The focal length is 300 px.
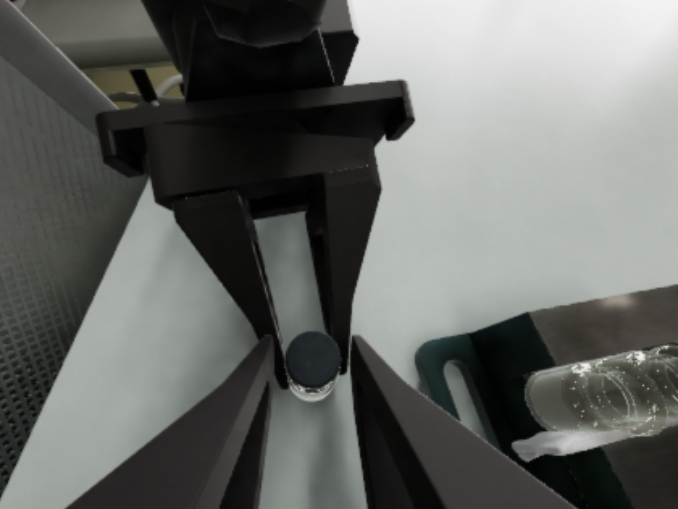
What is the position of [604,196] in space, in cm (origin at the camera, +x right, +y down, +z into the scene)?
(17.3, -3.8, 21.1)

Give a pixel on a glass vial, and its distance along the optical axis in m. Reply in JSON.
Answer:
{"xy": [627, 391], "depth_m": 0.097}

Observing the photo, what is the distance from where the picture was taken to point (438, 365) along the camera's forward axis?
135 mm

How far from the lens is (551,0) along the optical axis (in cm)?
37.0

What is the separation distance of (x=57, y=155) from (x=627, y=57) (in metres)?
0.475

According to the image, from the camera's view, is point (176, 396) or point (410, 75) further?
point (410, 75)

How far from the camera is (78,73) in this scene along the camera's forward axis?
0.155m

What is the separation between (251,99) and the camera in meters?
0.092

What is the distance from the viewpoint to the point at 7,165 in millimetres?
130

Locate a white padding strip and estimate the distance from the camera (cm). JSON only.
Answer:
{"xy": [560, 441], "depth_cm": 9.1}

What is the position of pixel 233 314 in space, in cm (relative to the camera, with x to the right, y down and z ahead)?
(-5.4, 3.0, 14.5)

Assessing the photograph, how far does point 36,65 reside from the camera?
13.8 centimetres

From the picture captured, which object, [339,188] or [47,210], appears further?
[47,210]

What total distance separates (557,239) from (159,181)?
0.688 ft

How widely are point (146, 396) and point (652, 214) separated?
30.7 centimetres

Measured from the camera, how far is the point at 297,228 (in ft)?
0.573

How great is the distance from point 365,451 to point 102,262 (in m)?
0.176

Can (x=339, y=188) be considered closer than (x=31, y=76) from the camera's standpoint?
Yes

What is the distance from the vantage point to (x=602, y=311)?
0.115m

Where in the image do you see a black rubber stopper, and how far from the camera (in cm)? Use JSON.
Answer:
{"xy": [315, 365], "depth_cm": 9.9}
